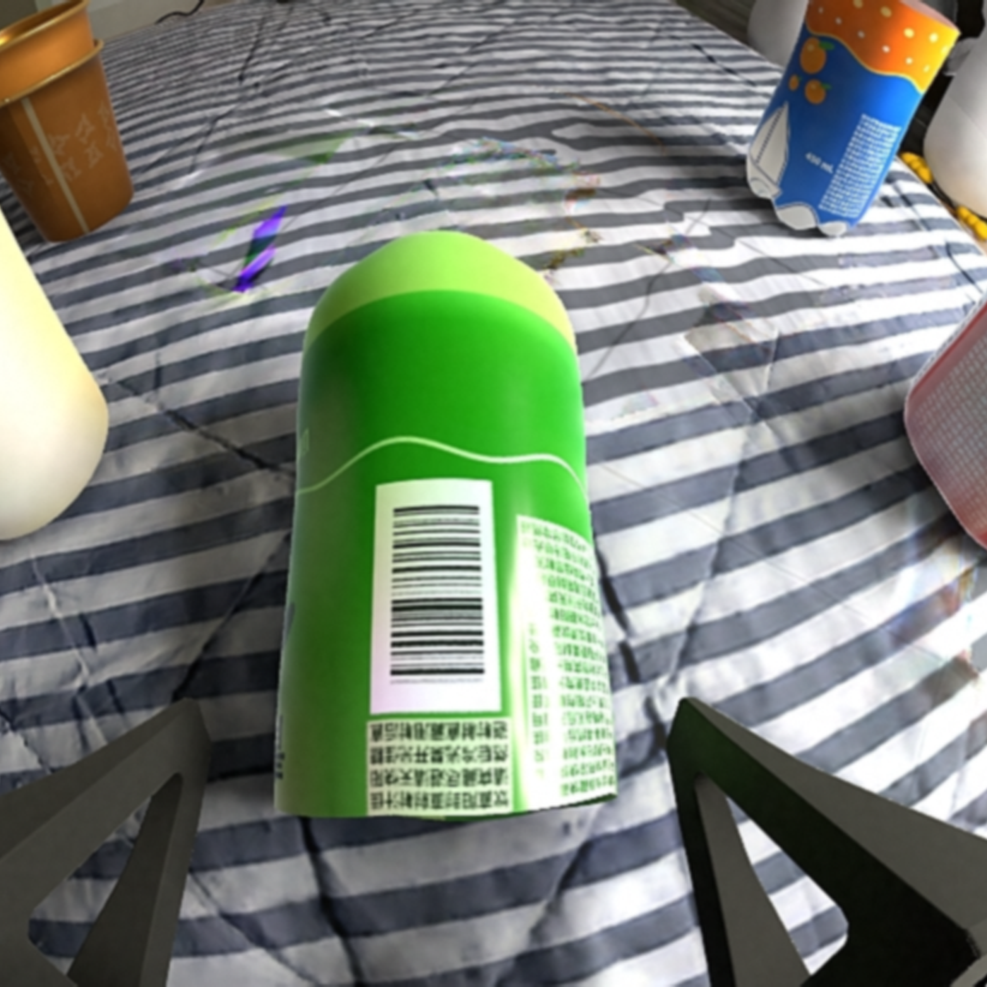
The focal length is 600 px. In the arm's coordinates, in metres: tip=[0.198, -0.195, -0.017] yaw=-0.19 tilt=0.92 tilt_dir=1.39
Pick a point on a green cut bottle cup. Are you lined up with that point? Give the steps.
Green cut bottle cup: at (444, 485)
Spot straight below the gripper: (440, 746)
Offset right in the picture ~ 0.002 m
Offset up in the picture ~ 0.034 m
Picture right, in the arm's axes = (cos(yaw), sin(yaw)) = (cos(-0.19), sin(-0.19)) = (0.982, -0.189)
Picture up, in the arm's axes = (-sin(yaw), cos(yaw)) = (0.189, 0.982)
Move = offset right * picture right + offset up * picture up = 0.002 * (0.982, -0.189) + 0.034 * (0.189, 0.982) = (0.008, 0.033) m
Target = tip + move = (0.198, -0.195) + (0.008, 0.033) = (0.206, -0.162) m
Distance to move = sqrt(0.008**2 + 0.033**2) = 0.034 m
Lined up (within 0.02 m)? 0.034 >= 0.02, so no
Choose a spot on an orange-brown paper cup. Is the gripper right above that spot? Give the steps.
Orange-brown paper cup: at (55, 129)
Spot straight below the gripper: (440, 746)
Offset right in the picture ~ -0.156 m
Offset up in the picture ~ 0.207 m
Picture right, in the arm's axes = (cos(yaw), sin(yaw)) = (cos(-0.19), sin(-0.19)) = (0.982, -0.189)
Picture up, in the arm's axes = (-sin(yaw), cos(yaw)) = (0.189, 0.982)
Move = offset right * picture right + offset up * picture up = -0.156 * (0.982, -0.189) + 0.207 * (0.189, 0.982) = (-0.114, 0.233) m
Target = tip + move = (0.198, -0.195) + (-0.114, 0.233) = (0.084, 0.038) m
Distance to move = sqrt((-0.114)**2 + 0.233**2) = 0.259 m
Lined up (within 0.02 m)? 0.259 >= 0.02, so no
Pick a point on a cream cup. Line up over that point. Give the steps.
Cream cup: at (12, 400)
Spot straight below the gripper: (440, 746)
Offset right in the picture ~ -0.107 m
Offset up in the picture ~ 0.068 m
Picture right, in the arm's axes = (cos(yaw), sin(yaw)) = (cos(-0.19), sin(-0.19)) = (0.982, -0.189)
Picture up, in the arm's axes = (-sin(yaw), cos(yaw)) = (0.189, 0.982)
Move = offset right * picture right + offset up * picture up = -0.107 * (0.982, -0.189) + 0.068 * (0.189, 0.982) = (-0.092, 0.087) m
Target = tip + move = (0.198, -0.195) + (-0.092, 0.087) = (0.106, -0.108) m
Distance to move = sqrt((-0.092)**2 + 0.087**2) = 0.127 m
Lined up before the move (within 0.02 m)? 0.127 >= 0.02, so no
